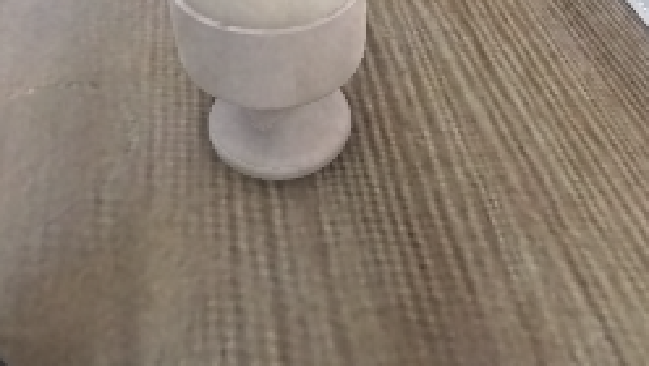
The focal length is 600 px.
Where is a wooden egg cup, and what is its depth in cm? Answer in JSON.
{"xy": [270, 82], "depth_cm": 13.7}
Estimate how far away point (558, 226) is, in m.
0.17
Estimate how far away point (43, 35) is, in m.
0.20
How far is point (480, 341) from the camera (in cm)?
14.6
